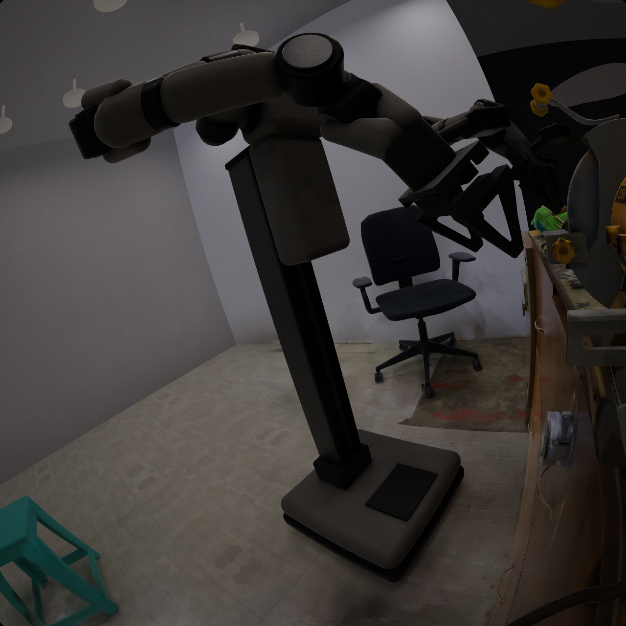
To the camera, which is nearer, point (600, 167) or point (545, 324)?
point (600, 167)

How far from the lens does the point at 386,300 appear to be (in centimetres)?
166.6

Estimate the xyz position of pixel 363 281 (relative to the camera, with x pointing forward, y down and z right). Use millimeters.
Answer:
(1593, -165, 269)

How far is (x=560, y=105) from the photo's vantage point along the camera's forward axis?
0.504ft

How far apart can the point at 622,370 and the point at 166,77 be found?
1.339ft

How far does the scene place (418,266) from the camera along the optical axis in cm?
180.8

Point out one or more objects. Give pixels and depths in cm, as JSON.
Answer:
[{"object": "turquoise plastic stool", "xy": [82, 551], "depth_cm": 76.0}, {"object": "black office chair", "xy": [389, 253], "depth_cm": 179.7}]

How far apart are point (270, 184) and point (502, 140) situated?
0.47 metres

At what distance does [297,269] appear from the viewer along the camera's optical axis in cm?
74.2

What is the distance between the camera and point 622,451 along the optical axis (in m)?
0.08

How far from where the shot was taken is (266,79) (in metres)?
0.22

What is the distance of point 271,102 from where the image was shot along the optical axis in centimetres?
49.9

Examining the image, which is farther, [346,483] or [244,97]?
[346,483]

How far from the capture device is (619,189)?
0.12 meters

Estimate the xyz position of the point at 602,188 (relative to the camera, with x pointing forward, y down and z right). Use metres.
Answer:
(0.150, -0.101, 0.235)

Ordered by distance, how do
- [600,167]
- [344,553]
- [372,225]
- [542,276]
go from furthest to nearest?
1. [372,225]
2. [344,553]
3. [542,276]
4. [600,167]

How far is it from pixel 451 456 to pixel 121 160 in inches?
44.41

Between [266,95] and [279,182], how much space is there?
0.34m
